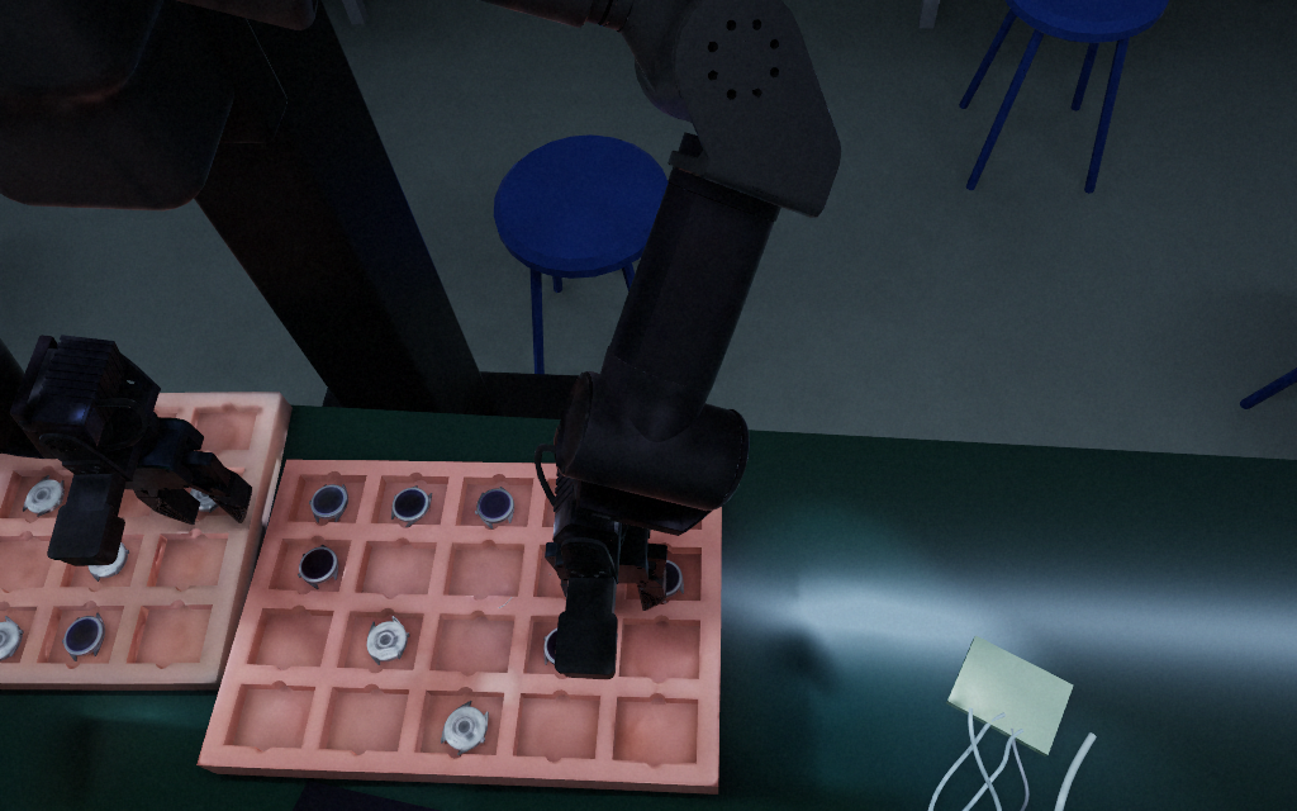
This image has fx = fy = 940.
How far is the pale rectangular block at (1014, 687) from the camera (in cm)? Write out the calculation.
True size ≈ 7.7 cm
Endpoints: (994, 729), (1028, 662)
Size in the image = √((1028 - 994)² + (729 - 662)²) = 75 px
Depth = focal length × true size / size in the image = 940 × 7.7 / 75 = 96.5 cm
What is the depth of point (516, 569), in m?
1.023
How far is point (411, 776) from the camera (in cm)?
90.9
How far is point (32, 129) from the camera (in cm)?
66.4
